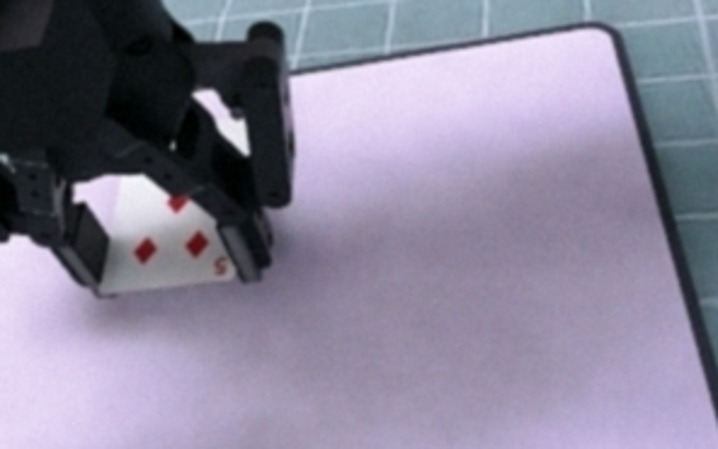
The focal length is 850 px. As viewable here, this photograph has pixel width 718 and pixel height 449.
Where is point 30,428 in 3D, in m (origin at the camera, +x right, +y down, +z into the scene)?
(-0.128, 0.079, 0.318)

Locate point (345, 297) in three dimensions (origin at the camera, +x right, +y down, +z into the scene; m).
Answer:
(-0.006, 0.029, 0.331)

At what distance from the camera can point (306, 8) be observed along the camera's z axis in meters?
0.466

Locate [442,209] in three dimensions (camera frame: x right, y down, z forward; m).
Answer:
(0.034, -0.005, 0.352)

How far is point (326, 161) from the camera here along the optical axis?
0.383m

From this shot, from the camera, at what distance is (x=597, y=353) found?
0.296 metres

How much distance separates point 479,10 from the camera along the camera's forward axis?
1.432 feet

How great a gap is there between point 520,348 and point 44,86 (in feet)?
0.638

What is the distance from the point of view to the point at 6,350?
13.59 inches

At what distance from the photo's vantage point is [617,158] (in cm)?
35.2

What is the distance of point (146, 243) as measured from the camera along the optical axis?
0.338 metres

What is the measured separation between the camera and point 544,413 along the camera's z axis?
285mm

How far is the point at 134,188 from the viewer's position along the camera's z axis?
359 millimetres
